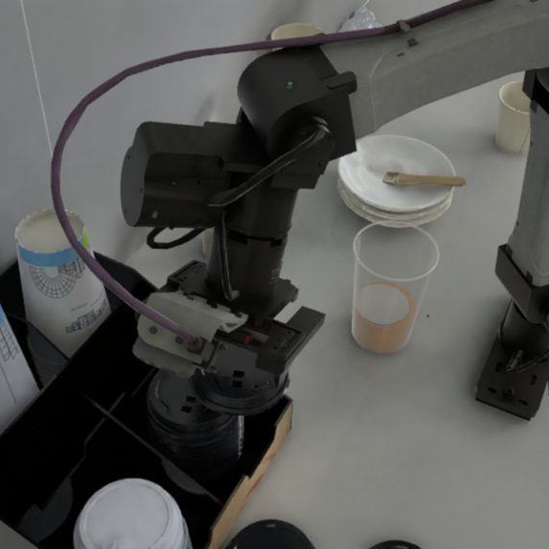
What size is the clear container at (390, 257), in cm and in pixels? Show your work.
Real span ≈ 15.0 cm
Opposite edges: (394, 351), (396, 221)
Span in pixels = √((396 − 394)² + (351 − 221)²) = 130 px
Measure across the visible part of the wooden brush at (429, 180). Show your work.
Real span ≈ 11.8 cm
Opposite edges: (383, 178), (467, 183)
Span in pixels = √((467 − 383)² + (183 − 178)²) = 84 px
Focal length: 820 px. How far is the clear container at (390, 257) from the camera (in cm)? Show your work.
Depth = focal length × real span / span in pixels = 820 × 15.0 / 130 = 94.6 cm
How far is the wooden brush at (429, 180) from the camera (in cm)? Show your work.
Depth = focal length × real span / span in pixels = 820 × 11.8 / 84 = 115.2 cm
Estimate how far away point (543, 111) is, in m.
0.693
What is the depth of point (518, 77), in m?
1.404
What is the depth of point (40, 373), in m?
0.788
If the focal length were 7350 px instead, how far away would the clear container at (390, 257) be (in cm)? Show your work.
Depth = focal length × real span / span in pixels = 7350 × 15.0 / 130 = 848.1 cm
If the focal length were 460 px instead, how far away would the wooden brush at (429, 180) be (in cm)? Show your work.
Depth = focal length × real span / span in pixels = 460 × 11.8 / 84 = 64.6 cm
